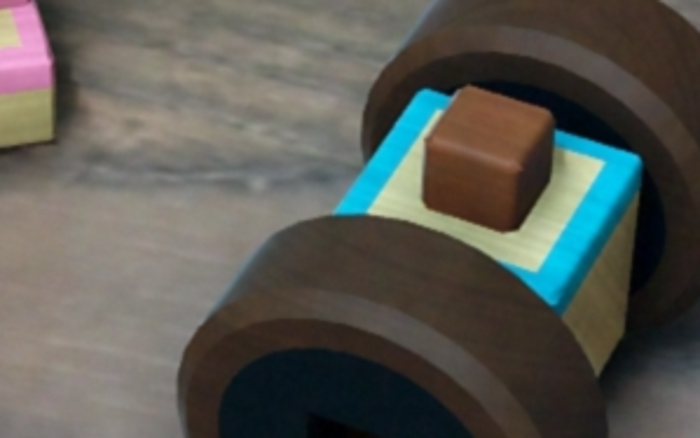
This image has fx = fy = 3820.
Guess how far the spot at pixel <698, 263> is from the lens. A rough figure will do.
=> 20 inches from the camera.
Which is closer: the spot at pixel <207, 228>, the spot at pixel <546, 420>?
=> The spot at pixel <546, 420> is closest.
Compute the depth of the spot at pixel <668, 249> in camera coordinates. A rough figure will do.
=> Its depth is about 20 inches.
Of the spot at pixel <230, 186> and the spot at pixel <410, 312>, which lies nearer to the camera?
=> It's the spot at pixel <410, 312>.
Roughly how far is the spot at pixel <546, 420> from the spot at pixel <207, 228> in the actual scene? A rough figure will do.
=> 4 inches
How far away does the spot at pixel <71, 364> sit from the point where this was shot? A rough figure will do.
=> The spot at pixel <71, 364> sits about 20 inches away.
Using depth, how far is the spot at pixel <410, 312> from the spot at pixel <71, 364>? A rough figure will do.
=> Straight line: 3 inches.
